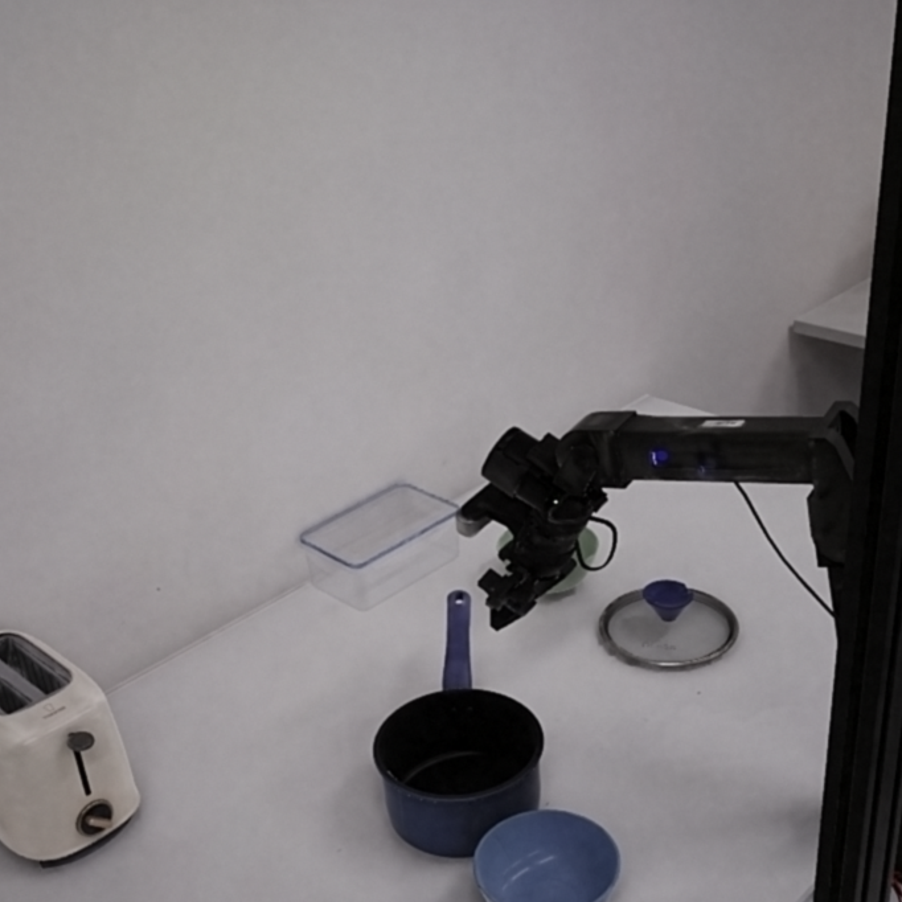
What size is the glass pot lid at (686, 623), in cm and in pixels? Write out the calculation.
Actual size ~ 17.1 cm
Opposite edges: (599, 623), (739, 623)
Size in pixels = 739 - 599 = 140 px
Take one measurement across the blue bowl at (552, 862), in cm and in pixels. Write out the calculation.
Actual size ~ 13.3 cm
Opposite edges: (473, 873), (618, 873)
Size in pixels = 618 - 473 = 145 px
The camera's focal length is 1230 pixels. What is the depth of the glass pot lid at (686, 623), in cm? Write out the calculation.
Depth = focal length * actual size / size in pixels = 1230 * 17.1 / 140 = 150.2 cm
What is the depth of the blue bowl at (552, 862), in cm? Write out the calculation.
Depth = focal length * actual size / size in pixels = 1230 * 13.3 / 145 = 112.8 cm
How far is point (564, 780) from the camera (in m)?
1.30
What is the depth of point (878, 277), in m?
0.63
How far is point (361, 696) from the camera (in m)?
1.45
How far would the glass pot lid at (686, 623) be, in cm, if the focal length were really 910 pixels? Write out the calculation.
Depth = focal length * actual size / size in pixels = 910 * 17.1 / 140 = 111.2 cm
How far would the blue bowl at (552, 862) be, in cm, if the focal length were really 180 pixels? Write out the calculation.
Depth = focal length * actual size / size in pixels = 180 * 13.3 / 145 = 16.5 cm
